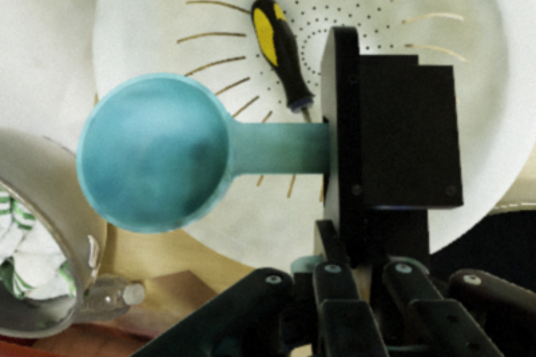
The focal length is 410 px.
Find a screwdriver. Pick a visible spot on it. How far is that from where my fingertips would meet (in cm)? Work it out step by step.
Where the fingertips would meet: at (340, 242), depth ≈ 16.9 cm
Screwdriver: at (297, 92), depth ≈ 31.8 cm
Forward = object depth − fingertip depth = 31.8 − 16.9 = 14.9 cm
Right of the fingertips ≈ -1.0 cm
Down from the fingertips ≈ -9.8 cm
Straight-line distance = √(forward² + right² + down²) = √(14.9² + (-1.0)² + (-9.8)²) = 17.9 cm
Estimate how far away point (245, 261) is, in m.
0.318
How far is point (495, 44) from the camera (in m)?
0.220
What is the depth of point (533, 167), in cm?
39.7
